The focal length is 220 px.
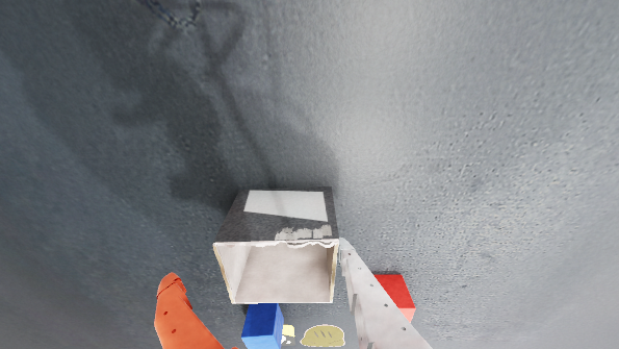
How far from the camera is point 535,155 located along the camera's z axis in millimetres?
134

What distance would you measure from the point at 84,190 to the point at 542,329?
43.8cm

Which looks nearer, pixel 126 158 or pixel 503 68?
pixel 503 68

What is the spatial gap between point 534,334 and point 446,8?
337mm

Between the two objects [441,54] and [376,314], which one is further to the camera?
[441,54]

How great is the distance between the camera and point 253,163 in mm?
138

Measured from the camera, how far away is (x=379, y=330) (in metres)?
0.079

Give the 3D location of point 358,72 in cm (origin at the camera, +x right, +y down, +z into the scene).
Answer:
(2.5, -5.3, 11.3)

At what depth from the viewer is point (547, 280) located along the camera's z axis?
0.191 m

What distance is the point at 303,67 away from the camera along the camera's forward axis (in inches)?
4.40

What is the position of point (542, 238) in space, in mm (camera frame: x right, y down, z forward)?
(180, 49, 167)

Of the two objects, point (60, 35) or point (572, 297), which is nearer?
point (60, 35)

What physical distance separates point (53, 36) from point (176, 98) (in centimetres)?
5.8

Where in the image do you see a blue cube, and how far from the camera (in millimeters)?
(271, 317), 195 millimeters

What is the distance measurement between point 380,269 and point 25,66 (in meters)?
0.257

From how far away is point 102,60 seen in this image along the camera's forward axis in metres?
0.111

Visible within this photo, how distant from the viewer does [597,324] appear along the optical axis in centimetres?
22.4

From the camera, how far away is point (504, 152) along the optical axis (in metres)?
0.133

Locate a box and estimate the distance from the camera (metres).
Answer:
[257,260], 0.152 metres
